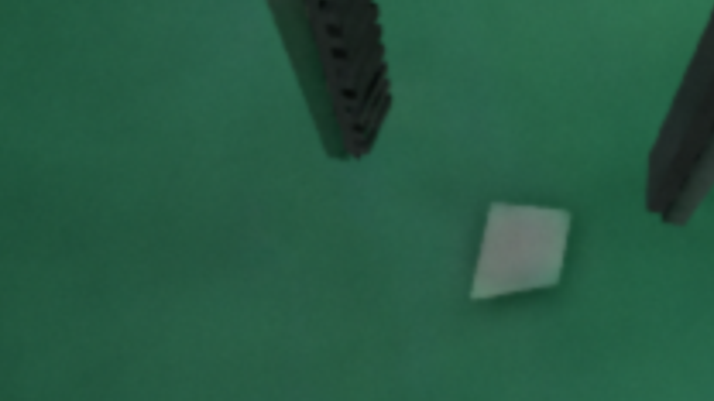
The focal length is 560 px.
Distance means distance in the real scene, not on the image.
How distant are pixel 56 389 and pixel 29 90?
3.55 inches

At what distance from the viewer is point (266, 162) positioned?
7.16 inches

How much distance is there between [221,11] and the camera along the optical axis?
0.668ft

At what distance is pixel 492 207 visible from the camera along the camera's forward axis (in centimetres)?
15.7

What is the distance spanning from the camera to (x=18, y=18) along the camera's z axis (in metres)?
0.219

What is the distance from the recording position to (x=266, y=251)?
173 millimetres

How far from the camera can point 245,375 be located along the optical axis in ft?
0.538

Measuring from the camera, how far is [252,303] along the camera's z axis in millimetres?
169

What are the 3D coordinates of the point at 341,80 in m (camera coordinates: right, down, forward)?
(-0.001, -0.017, 0.080)

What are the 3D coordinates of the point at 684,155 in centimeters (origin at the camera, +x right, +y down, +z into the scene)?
(4.5, -0.6, 6.7)

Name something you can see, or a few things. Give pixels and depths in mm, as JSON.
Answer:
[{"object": "small pale quadrilateral", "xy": [516, 248], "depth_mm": 152}]

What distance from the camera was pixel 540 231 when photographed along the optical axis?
152mm
